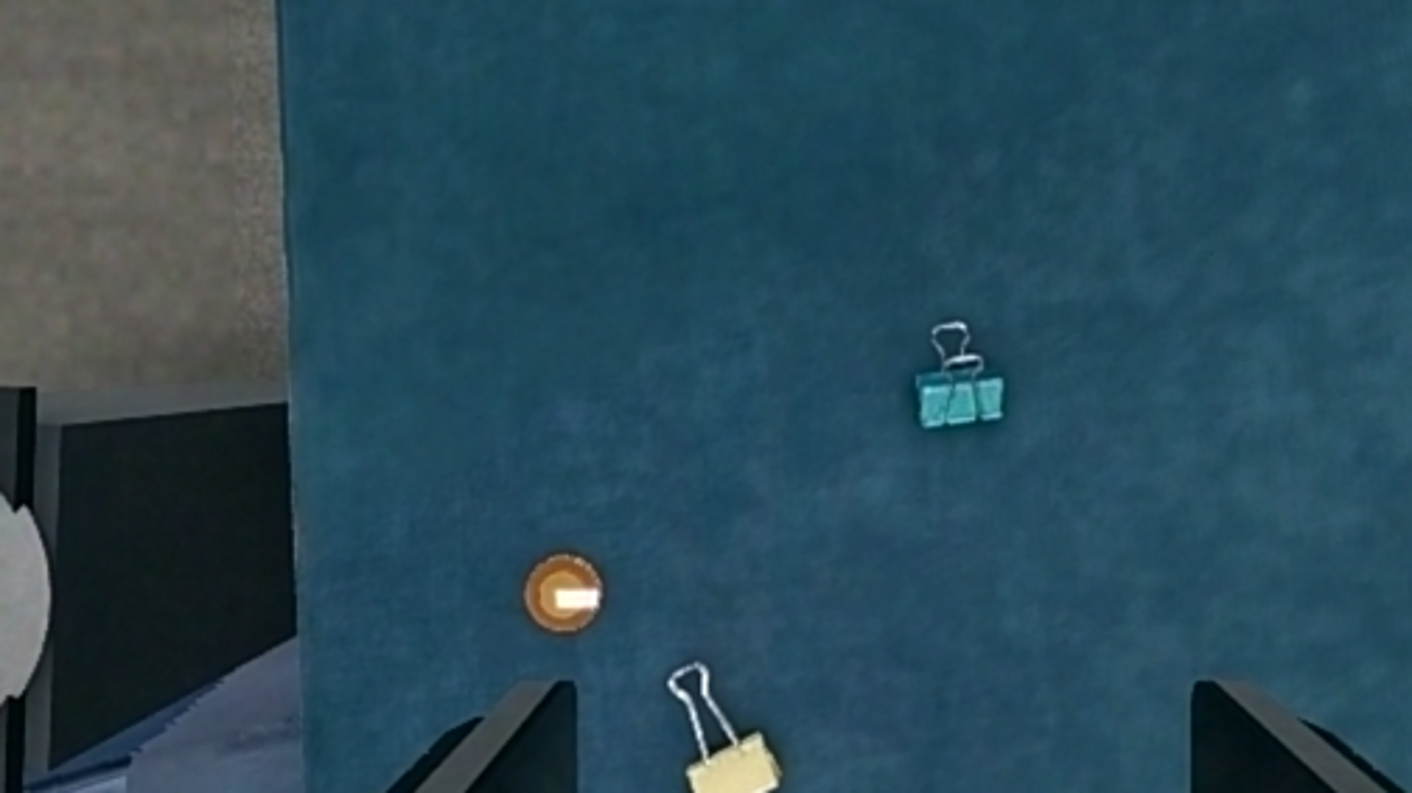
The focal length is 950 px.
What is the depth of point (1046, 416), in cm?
38.6
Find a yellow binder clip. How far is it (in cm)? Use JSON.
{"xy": [721, 780], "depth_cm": 37.4}
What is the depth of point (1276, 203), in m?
0.387
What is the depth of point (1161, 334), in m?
0.386
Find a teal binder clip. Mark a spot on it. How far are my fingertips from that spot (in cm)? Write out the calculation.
Where the fingertips would meet: at (882, 731), depth ≈ 13.8 cm
Teal binder clip: at (959, 393), depth ≈ 37.1 cm
Forward = object depth - fingertip depth = 37.1 - 13.8 = 23.3 cm
Right of the fingertips ≈ 4.0 cm
Down from the fingertips ≈ -3.8 cm
Total distance = √(forward² + right² + down²) = √(23.3² + 4.0² + (-3.8)²) = 23.9 cm
